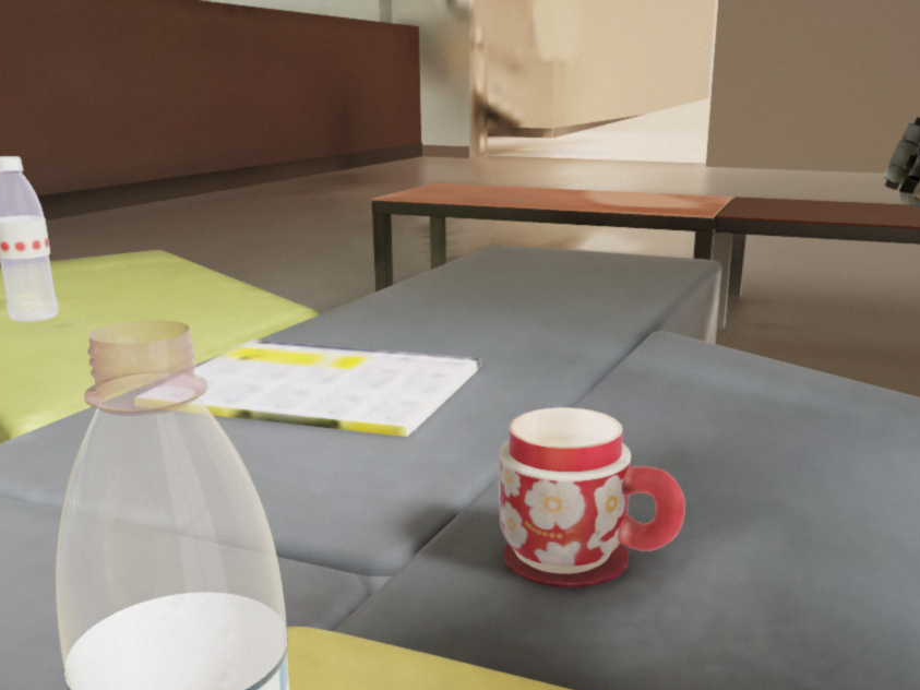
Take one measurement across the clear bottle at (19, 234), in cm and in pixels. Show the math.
Real size: about 20.0 cm
Opposite edges: (9, 170), (34, 320)
Apparent size = sqrt((34 - 9)^2 + (320 - 170)^2) = 152 px
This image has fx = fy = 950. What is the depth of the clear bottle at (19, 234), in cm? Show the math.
Distance from the camera = focal length * real size / apparent size = 950 * 20.0 / 152 = 125.0 cm
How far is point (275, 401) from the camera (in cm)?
97.5
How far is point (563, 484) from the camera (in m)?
0.622
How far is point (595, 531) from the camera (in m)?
0.638
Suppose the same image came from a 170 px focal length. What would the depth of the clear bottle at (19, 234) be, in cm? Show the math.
Distance from the camera = focal length * real size / apparent size = 170 * 20.0 / 152 = 22.4 cm
